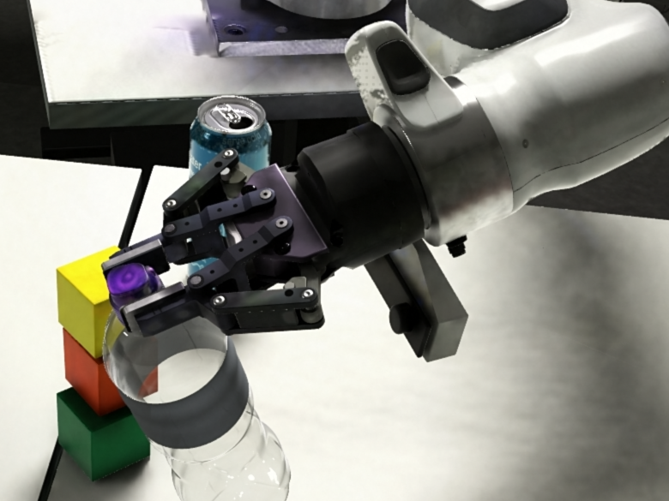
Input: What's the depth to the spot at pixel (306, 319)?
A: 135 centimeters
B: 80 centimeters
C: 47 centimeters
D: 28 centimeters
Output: B
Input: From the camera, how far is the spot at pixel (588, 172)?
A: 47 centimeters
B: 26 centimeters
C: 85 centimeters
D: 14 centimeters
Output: C
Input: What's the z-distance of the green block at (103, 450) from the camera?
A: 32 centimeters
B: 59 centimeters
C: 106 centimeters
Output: C
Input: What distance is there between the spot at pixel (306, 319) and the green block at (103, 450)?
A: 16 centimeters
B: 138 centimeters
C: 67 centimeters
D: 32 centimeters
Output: D
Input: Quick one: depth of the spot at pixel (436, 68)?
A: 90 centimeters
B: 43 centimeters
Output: A
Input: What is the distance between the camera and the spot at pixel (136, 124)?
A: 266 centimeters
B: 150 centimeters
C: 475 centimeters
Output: B
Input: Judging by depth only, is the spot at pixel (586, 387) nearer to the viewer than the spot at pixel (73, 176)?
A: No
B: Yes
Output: B
